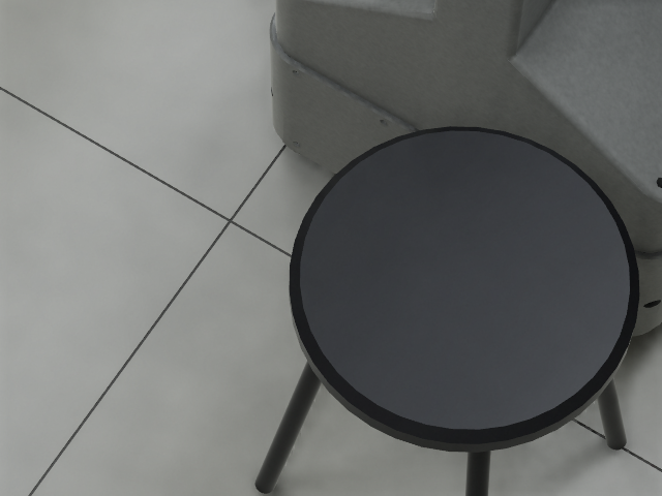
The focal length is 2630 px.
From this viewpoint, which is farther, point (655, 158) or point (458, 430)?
point (655, 158)

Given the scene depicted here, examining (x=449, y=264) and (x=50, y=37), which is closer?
(x=449, y=264)

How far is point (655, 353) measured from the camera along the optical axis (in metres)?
2.867

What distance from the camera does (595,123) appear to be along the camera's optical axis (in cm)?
251.6

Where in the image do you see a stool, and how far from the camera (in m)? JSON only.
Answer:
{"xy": [420, 274], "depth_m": 2.388}

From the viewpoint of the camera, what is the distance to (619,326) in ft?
7.766

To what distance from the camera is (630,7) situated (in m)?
2.549

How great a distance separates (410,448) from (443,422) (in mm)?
496

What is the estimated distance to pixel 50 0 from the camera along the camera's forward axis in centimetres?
305.6

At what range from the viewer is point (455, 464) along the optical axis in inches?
110.62

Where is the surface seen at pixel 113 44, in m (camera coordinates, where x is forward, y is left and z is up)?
(3.031, 0.251, 0.234)

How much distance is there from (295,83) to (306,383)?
1.247 feet

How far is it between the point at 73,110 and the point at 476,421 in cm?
84.8

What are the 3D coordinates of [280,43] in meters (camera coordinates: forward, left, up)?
(2.744, 0.052, 0.213)

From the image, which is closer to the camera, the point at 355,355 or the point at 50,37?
the point at 355,355

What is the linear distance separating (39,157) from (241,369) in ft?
1.139

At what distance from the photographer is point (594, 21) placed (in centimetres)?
252.8

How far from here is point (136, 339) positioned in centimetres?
287.0
